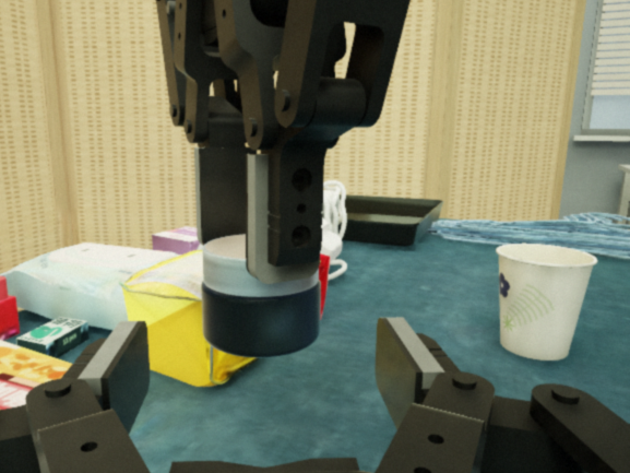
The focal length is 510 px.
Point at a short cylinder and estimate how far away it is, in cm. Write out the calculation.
Pixel: (277, 322)
Opposite edges: (202, 319), (319, 318)
Size in pixels = √((319 - 202)² + (319 - 318)²) = 117 px
Real size ≈ 4.0 cm
Distance from the camera = focal length · real size / size in pixels = 510 · 4.0 / 117 = 17.4 cm
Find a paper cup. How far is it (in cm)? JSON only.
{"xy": [549, 314], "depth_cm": 40.6}
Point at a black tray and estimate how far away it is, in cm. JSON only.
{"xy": [360, 227], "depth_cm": 80.8}
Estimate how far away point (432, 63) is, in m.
1.296
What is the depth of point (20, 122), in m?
1.230
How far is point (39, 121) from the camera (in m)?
1.275
